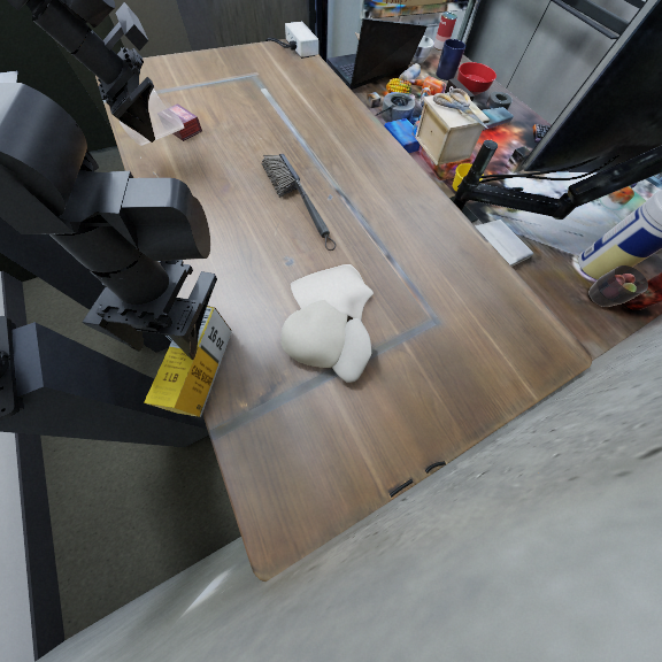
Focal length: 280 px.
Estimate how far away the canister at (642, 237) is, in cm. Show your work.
True span ≈ 10.9 cm
Opposite edges: (628, 215), (652, 254)
Span in pixels = √((652 - 628)² + (254 - 215)²) = 46 px
Depth = focal length × true span / span in pixels = 280 × 10.9 / 46 = 66.3 cm
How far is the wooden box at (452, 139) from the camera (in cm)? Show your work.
True span ≈ 18.3 cm
Opposite edges: (419, 122), (473, 150)
Span in pixels = √((473 - 419)² + (150 - 122)²) = 61 px
Depth = focal length × true span / span in pixels = 280 × 18.3 / 61 = 84.0 cm
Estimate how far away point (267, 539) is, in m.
0.415
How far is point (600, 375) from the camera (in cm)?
49.7
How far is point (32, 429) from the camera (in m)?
0.570
